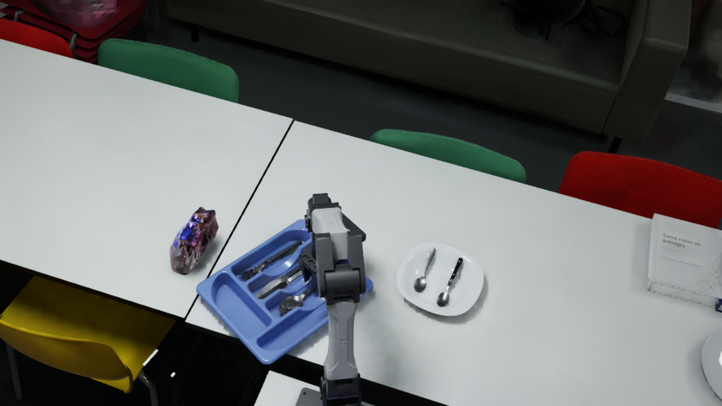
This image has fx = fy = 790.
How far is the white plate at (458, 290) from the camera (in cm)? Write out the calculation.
Real size ≈ 21.3 cm
Edge pixels: (402, 260), (477, 297)
Apparent size = √((477 − 402)² + (297 − 260)²) = 84 px
Distance = focal length × real size / apparent size = 790 × 21.3 / 84 = 200.3 cm
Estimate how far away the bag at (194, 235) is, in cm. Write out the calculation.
Real size ≈ 18.3 cm
Edge pixels: (173, 270), (211, 210)
Apparent size = √((211 − 173)² + (270 − 210)²) = 71 px
Distance = focal length × real size / apparent size = 790 × 18.3 / 71 = 203.6 cm
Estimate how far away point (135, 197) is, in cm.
215.0
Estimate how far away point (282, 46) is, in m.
3.481
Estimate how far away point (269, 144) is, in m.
2.316
